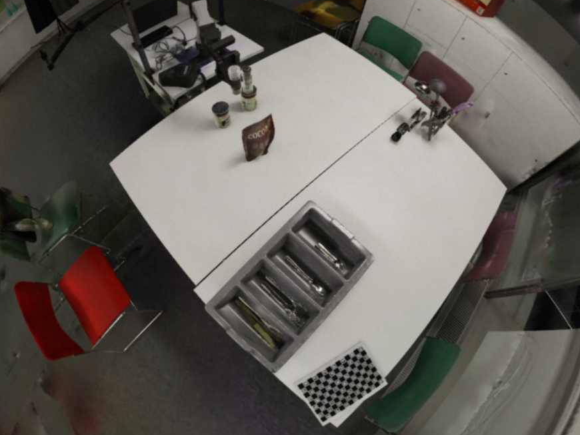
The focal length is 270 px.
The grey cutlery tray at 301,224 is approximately 31 cm in width.
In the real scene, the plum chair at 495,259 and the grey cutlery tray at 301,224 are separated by 101 cm, point to point.
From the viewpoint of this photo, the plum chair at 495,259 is 115 cm away.
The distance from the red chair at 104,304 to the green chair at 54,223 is 66 cm.
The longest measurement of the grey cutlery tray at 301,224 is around 53 cm.
